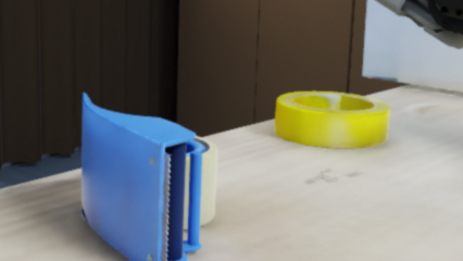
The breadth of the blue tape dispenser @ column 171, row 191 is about 8.9 centimetres.
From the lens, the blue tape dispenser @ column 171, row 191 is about 48.7 centimetres away.
